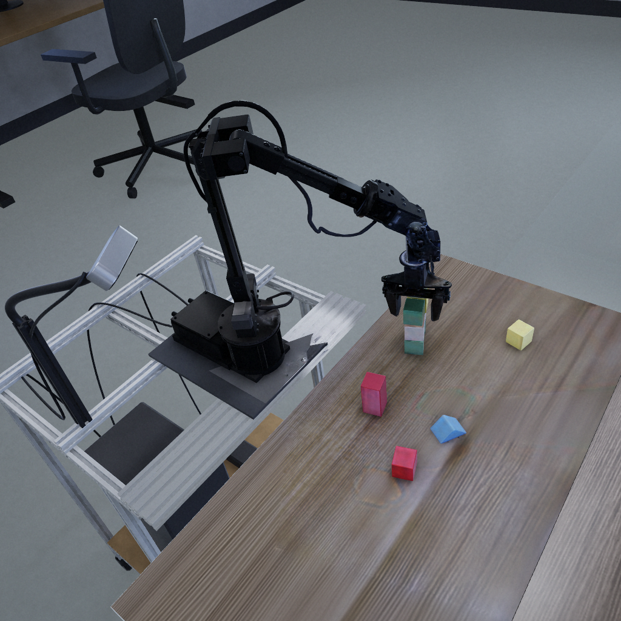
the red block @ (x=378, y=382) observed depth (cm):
82
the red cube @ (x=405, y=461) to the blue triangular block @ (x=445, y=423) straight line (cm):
9
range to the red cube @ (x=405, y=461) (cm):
76
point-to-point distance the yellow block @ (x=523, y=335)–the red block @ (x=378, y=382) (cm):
25
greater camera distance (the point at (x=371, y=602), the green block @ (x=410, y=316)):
green block @ (x=410, y=316)
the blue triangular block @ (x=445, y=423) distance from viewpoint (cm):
81
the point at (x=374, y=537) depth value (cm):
72
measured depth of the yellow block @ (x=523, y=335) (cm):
89
